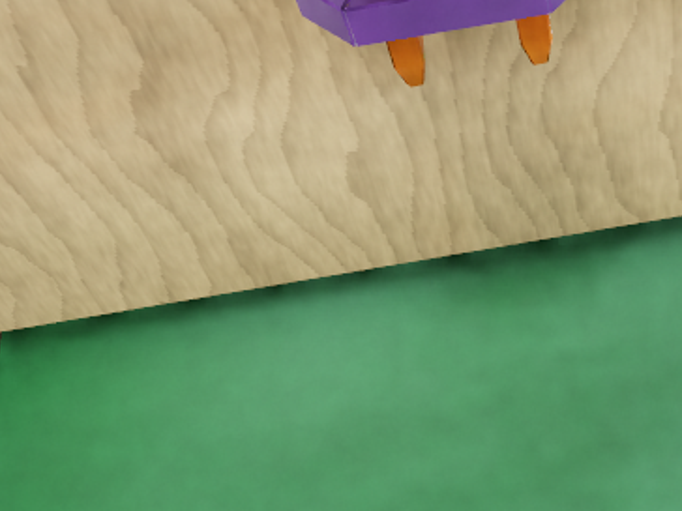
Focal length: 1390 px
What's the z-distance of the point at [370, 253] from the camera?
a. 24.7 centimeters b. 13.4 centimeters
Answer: a. 24.7 centimeters
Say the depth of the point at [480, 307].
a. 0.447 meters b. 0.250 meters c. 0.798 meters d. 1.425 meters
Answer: b. 0.250 meters
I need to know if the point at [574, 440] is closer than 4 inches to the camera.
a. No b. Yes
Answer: a. No
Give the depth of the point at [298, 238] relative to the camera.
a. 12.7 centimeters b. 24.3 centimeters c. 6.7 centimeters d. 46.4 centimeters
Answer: b. 24.3 centimeters
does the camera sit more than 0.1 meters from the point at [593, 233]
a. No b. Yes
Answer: b. Yes
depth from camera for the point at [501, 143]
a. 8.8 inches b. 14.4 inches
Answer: a. 8.8 inches
